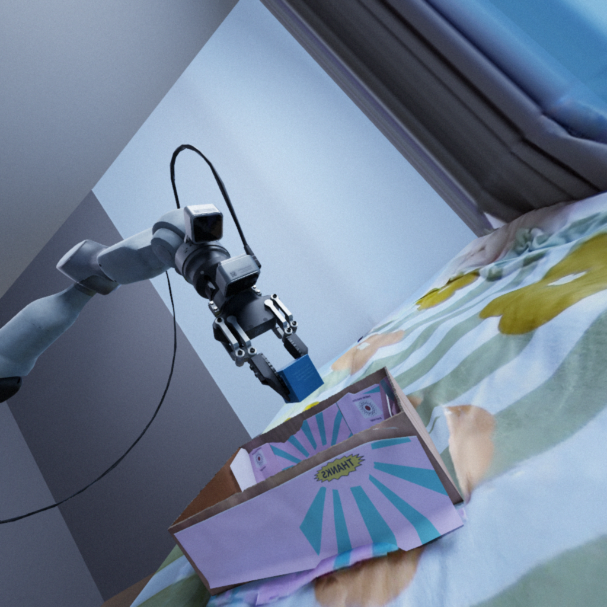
For this image, is point <249, 540> less than 10 centimeters away from the camera? Return a boolean. false
Depth of the small blue carton at <299, 387> from the viewer? Tell me briefly. Looks like 24 centimeters.
Measure point <216, 498> to the cardboard box at <359, 474>, straight line. Tell me briefly. My estimate is 26 centimeters.
Tell me how far into the scene point <378, 421> sits, measured from the camera. Tell me briefly. 37 centimeters, roughly.
Distance of the cardboard box at <359, 474> from the lens? Tell me briefly. The camera is 23 centimeters from the cardboard box at <359, 474>.
